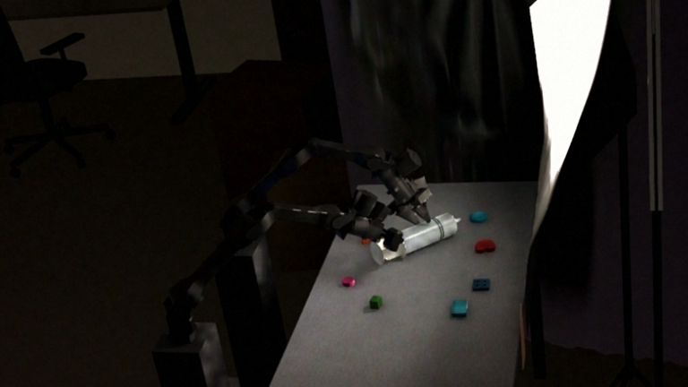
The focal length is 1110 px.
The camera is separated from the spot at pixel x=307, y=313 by 3.11 m.
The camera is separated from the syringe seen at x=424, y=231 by 3.30 m.
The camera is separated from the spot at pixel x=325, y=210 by 3.09 m.
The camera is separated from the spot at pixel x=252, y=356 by 3.64 m.
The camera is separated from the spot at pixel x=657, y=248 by 2.58 m.
